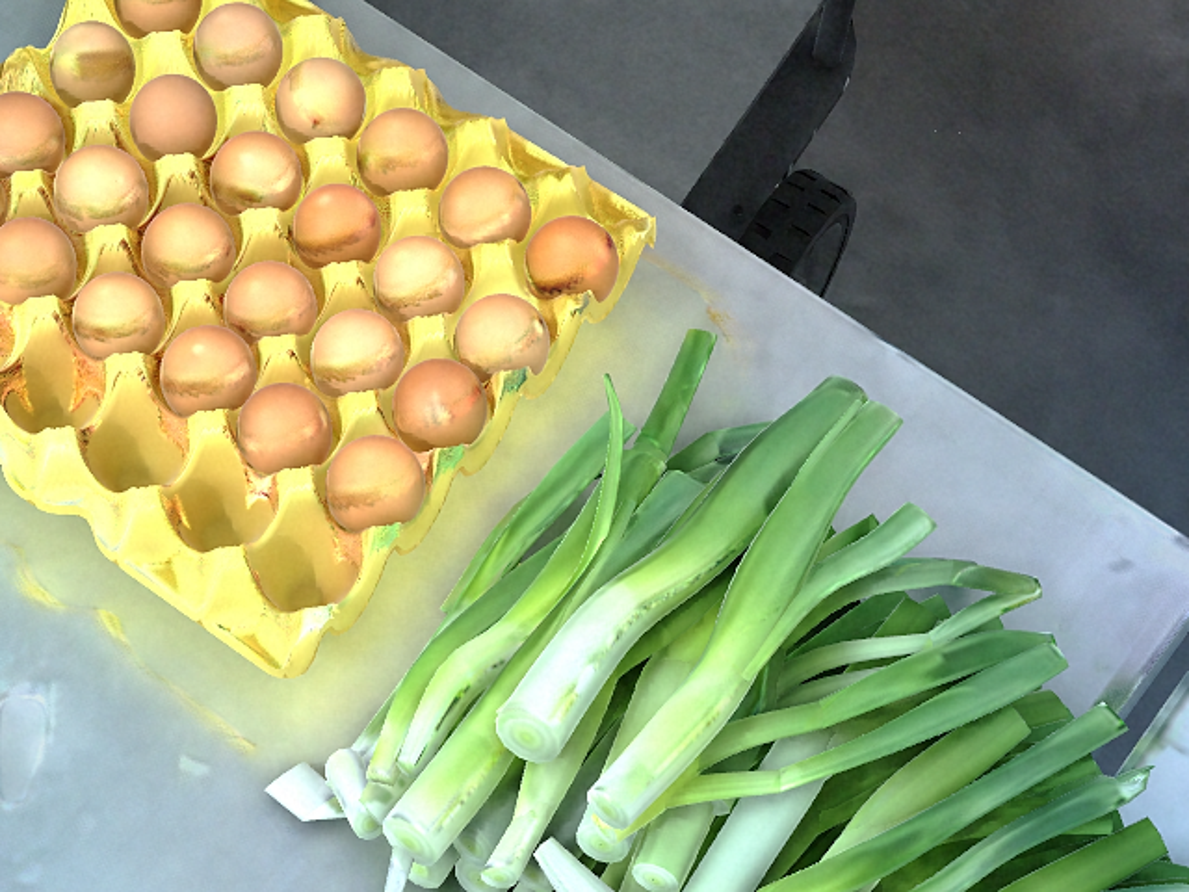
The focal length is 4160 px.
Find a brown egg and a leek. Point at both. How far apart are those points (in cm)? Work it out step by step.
Brown egg: pixel (209, 251), depth: about 191.8 cm
Leek: pixel (602, 643), depth: about 179.8 cm
Offset across the image: about 25.2 cm
Depth offset = 191.8 - 179.8 = 12.0 cm
Total distance = sqrt(offset across the image^2 + depth offset^2) = sqrt(25.2^2 + 12.0^2) = 27.9 cm
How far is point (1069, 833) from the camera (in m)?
1.812
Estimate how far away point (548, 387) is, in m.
1.979
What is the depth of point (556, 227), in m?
1.936
